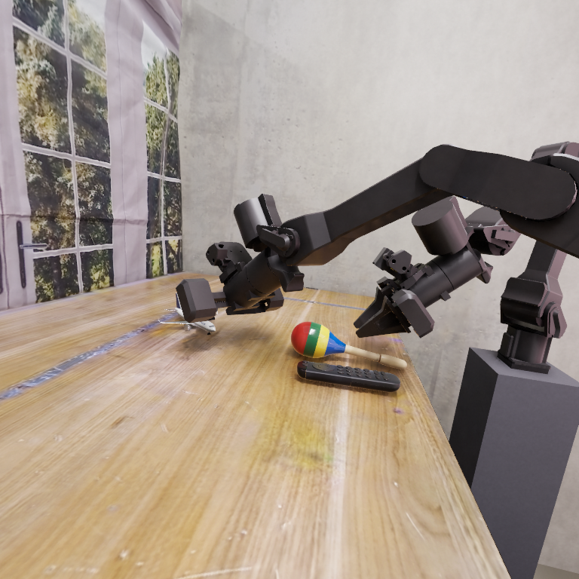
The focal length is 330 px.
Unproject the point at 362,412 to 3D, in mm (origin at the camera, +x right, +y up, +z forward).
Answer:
(87, -147, 395)

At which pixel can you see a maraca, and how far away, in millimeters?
(321,338), 523 millimeters

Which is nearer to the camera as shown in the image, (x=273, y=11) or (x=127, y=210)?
(x=127, y=210)

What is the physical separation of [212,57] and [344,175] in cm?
61.0

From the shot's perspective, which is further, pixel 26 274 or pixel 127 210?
pixel 127 210

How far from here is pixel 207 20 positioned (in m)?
1.13

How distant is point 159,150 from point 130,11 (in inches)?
13.00

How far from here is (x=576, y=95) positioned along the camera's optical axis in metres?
0.96

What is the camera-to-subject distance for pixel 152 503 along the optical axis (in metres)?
0.24

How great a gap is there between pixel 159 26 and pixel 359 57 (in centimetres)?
61.3

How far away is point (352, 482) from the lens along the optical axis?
283mm

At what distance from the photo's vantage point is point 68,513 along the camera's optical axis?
8.90 inches

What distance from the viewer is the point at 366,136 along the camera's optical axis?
1086mm

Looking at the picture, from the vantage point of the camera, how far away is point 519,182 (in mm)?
237

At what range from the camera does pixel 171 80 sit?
1065 millimetres

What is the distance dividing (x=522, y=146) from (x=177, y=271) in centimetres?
120.4

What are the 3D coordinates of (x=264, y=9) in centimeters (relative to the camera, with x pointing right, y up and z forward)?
(-8.0, 91.9, 108.8)

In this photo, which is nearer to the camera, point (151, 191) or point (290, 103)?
point (151, 191)
